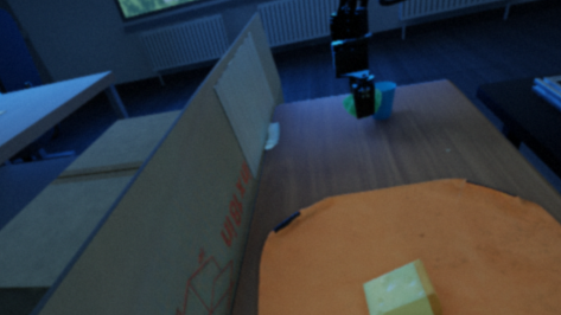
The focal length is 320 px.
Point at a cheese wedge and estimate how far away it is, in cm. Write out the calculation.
Location: (387, 302)
Endpoints: (370, 313), (433, 286)
Apparent size = √((433 - 370)² + (313 - 286)²) = 69 px
Real size ≈ 5.7 cm
Depth = focal length · real size / apparent size = 320 · 5.7 / 69 = 26.4 cm
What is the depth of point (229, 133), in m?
0.427
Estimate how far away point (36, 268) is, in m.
0.406
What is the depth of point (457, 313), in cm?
26.8
